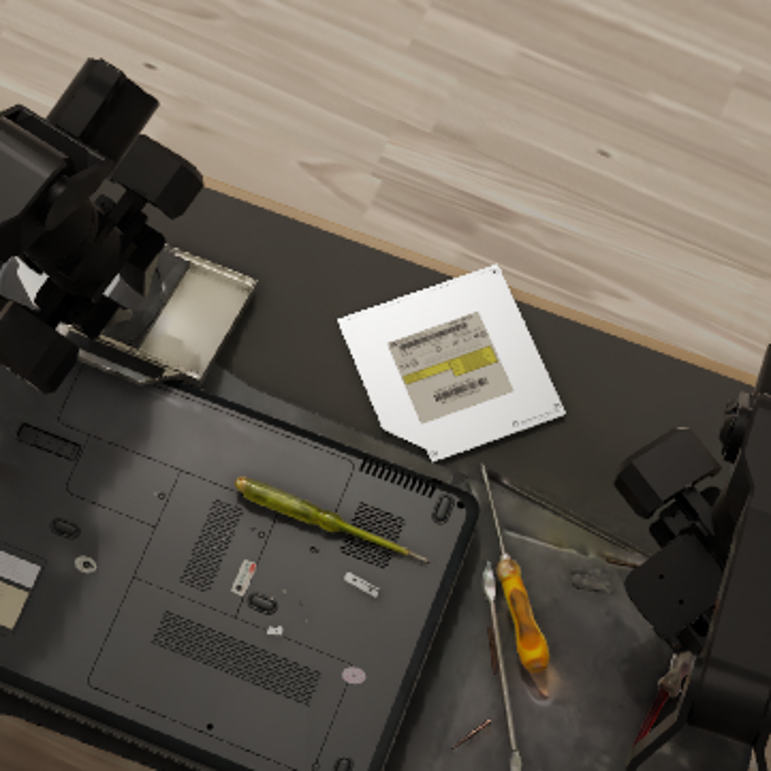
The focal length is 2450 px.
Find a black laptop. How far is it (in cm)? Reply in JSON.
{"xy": [56, 584], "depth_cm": 170.0}
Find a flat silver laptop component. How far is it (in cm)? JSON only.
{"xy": [470, 379], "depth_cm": 180.4}
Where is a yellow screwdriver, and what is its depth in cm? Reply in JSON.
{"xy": [537, 656], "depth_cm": 169.1}
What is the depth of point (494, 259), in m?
2.17
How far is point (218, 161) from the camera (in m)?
2.21
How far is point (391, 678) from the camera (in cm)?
166.9
